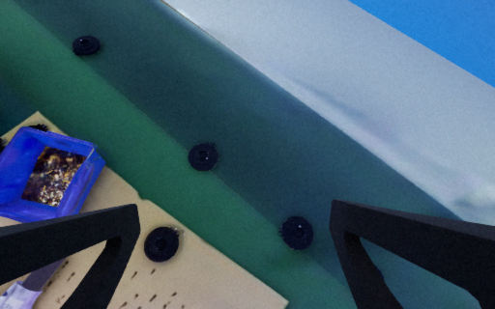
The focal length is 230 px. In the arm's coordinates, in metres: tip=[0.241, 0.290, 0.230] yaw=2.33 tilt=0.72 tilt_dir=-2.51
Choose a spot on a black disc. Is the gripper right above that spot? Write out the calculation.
Black disc: at (167, 240)
Spot straight below the gripper: (223, 246)
Error right in the image ≈ -0.085 m
Error up in the image ≈ 0.008 m
Image right, in the arm's axes = (cos(yaw), sin(yaw)) = (cos(2.33), sin(2.33)) = (-0.688, 0.725)
Image up, in the arm's axes = (-sin(yaw), cos(yaw)) = (-0.725, -0.688)
Move = error right × image right + error up × image up = -0.085 × (-0.688, 0.725) + 0.008 × (-0.725, -0.688) = (0.053, -0.067) m
New position = tip + move = (0.241, 0.290) + (0.053, -0.067) = (0.294, 0.223) m
Length of the move = √(0.053² + (-0.067)²) = 0.085 m
Lined up (within 0.02 m)? 0.085 ≥ 0.02, so no
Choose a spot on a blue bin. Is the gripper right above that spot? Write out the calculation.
Blue bin: at (17, 154)
Spot straight below the gripper: (223, 246)
Error right in the image ≈ -0.315 m
Error up in the image ≈ 0.128 m
Image right, in the arm's axes = (cos(yaw), sin(yaw)) = (cos(2.33), sin(2.33)) = (-0.688, 0.725)
Image up, in the arm's axes = (-sin(yaw), cos(yaw)) = (-0.725, -0.688)
Move = error right × image right + error up × image up = -0.315 × (-0.688, 0.725) + 0.128 × (-0.725, -0.688) = (0.124, -0.316) m
New position = tip + move = (0.241, 0.290) + (0.124, -0.316) = (0.365, -0.026) m
Length of the move = √(0.124² + (-0.316)²) = 0.339 m
Lined up (within 0.02 m)? 0.339 ≥ 0.02, so no
